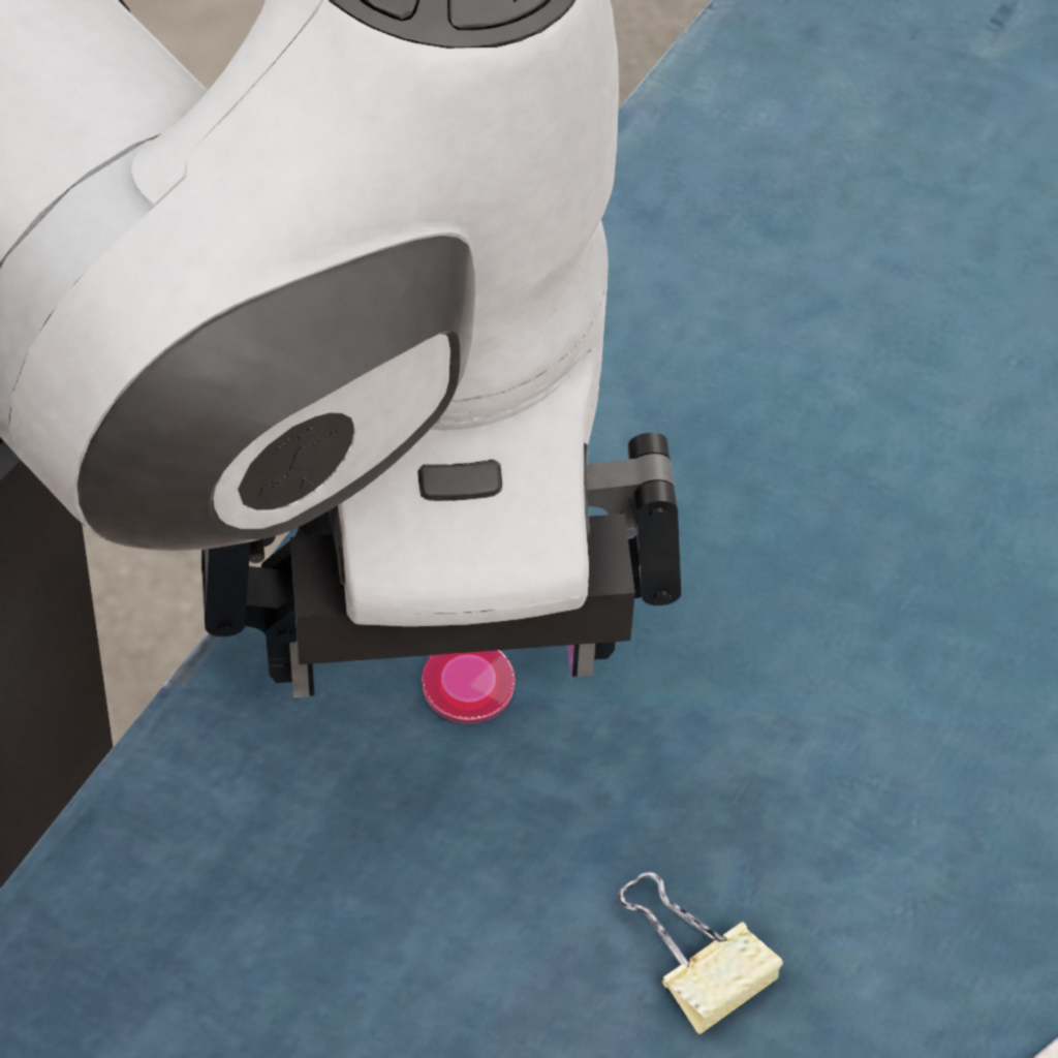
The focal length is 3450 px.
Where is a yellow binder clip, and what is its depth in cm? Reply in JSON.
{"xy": [728, 981], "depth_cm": 106.6}
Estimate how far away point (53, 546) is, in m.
1.238
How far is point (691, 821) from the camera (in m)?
1.110
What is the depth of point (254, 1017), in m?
1.069
